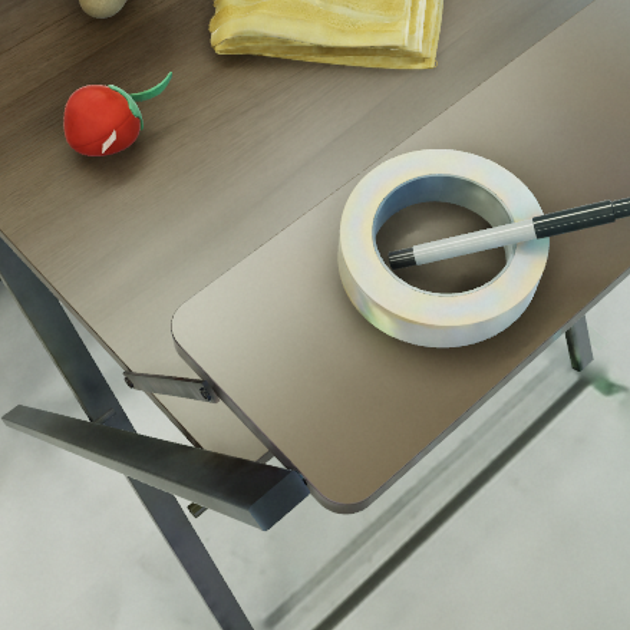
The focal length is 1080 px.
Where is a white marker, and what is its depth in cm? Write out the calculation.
Location: (441, 250)
Edge pixels: (388, 262), (533, 228)
Size in the image = √((533 - 388)² + (262 - 228)²) = 149 px
Physical size ≈ 7.8 cm
Depth = focal length · physical size / size in the image = 1080 · 7.8 / 149 = 56.5 cm
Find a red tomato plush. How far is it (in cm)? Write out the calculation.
Location: (116, 129)
Edge pixels: (115, 86), (125, 149)
Size in the image = √((125 - 115)² + (149 - 86)²) = 64 px
Physical size ≈ 4.4 cm
Depth = focal length · physical size / size in the image = 1080 · 4.4 / 64 = 74.2 cm
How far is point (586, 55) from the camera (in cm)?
67.5
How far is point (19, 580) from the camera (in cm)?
134.9
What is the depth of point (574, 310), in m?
0.584
